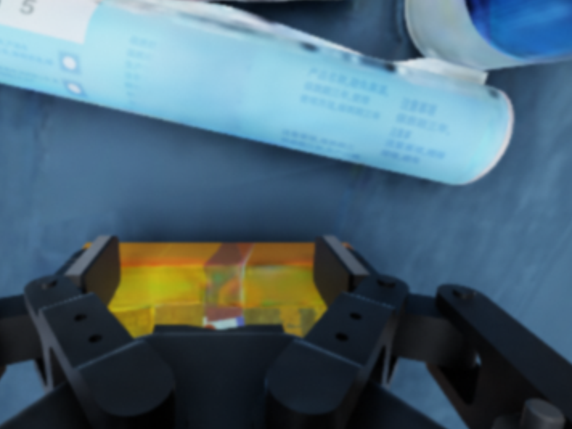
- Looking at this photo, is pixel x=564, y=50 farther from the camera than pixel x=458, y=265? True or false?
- false
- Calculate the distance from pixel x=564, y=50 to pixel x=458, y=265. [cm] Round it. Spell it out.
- thirteen centimetres
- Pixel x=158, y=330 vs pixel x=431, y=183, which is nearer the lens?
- pixel x=158, y=330
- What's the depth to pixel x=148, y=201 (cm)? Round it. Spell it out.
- eighteen centimetres
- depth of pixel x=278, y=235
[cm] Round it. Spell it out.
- twenty-one centimetres
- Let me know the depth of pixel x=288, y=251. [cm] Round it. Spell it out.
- nineteen centimetres
